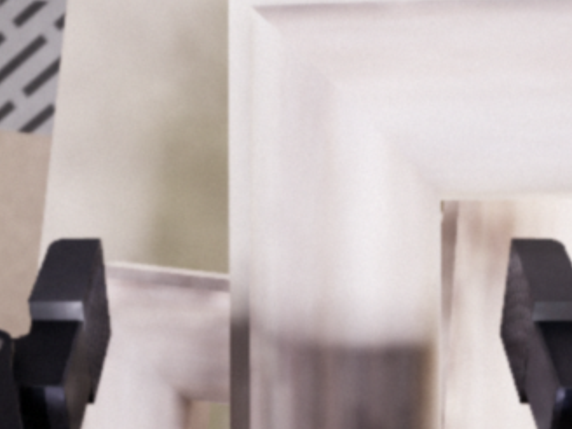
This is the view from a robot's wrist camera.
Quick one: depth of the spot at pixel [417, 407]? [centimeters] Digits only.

16.4

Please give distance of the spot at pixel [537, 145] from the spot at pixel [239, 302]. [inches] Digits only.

2.1

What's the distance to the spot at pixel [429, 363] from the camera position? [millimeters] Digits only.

166

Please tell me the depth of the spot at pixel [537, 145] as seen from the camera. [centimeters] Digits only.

16.0

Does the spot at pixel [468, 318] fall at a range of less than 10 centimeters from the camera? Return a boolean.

False

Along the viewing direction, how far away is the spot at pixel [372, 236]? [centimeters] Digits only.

16.2

